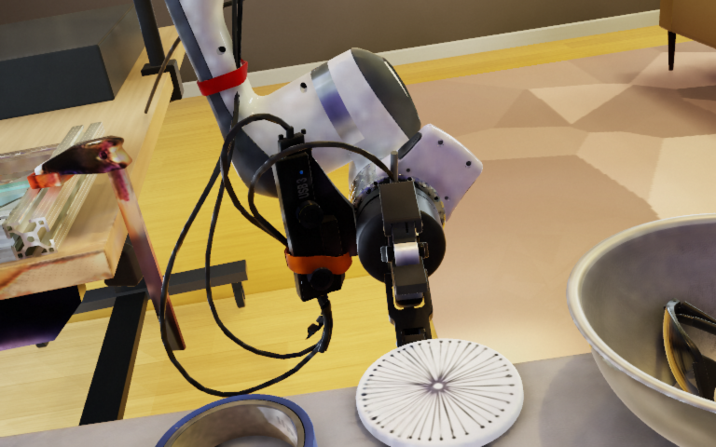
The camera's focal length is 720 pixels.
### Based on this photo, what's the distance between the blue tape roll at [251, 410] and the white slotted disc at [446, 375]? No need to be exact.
0.12 meters or so.

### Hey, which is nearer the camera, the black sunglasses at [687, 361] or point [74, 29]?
Closer: the black sunglasses at [687, 361]

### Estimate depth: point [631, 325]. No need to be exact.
Roughly 0.45 meters.

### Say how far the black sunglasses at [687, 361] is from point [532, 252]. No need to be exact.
1.71 meters or so.

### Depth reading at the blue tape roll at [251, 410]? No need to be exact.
It's about 0.43 meters away.

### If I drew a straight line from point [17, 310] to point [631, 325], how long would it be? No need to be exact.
About 0.54 meters.

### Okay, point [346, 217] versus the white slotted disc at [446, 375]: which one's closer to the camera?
The white slotted disc at [446, 375] is closer.

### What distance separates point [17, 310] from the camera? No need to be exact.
It's about 0.68 meters away.

